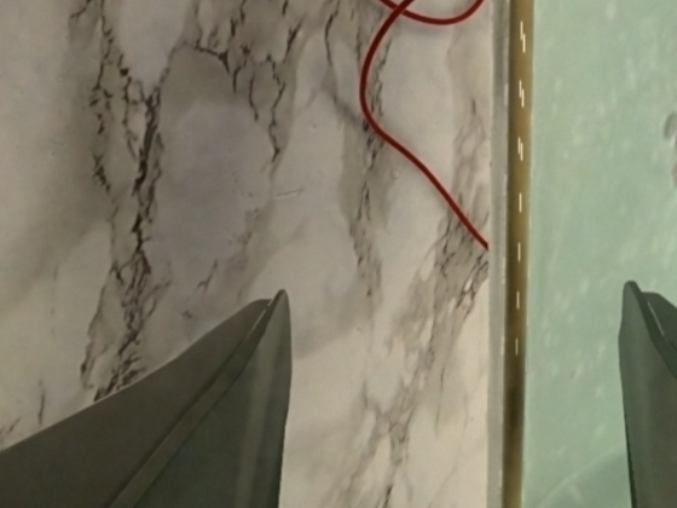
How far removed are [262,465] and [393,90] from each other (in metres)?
0.264

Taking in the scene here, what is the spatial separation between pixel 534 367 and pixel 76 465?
0.097m

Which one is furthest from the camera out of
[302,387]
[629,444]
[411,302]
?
[411,302]

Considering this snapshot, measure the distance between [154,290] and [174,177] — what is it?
0.127 ft

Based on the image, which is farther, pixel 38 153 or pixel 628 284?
pixel 38 153

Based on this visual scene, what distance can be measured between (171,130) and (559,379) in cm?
18.0

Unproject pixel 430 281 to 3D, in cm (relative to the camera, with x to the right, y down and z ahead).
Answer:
(4.0, 1.2, 40.2)

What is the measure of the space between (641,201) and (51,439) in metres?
0.123

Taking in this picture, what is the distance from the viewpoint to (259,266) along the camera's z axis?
34.5 cm

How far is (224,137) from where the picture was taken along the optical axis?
1.062 feet

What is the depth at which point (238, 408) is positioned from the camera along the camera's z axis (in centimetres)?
10.5

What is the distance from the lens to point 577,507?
0.179 m

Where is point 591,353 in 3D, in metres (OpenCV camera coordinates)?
(0.049, 0.019, 0.178)

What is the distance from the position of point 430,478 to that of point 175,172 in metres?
0.198

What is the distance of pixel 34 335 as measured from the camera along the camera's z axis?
0.300 metres

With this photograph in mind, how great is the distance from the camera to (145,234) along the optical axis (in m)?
0.314

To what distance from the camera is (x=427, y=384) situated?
41.5 cm

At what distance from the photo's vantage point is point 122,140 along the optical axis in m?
0.302

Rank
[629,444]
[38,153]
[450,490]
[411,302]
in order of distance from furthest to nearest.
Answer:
[450,490] → [411,302] → [38,153] → [629,444]

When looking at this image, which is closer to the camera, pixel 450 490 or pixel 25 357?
pixel 25 357

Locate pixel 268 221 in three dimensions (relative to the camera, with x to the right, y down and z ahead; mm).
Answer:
(-25, -12, 343)

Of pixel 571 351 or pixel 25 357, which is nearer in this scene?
pixel 571 351

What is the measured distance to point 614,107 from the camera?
16.1 cm
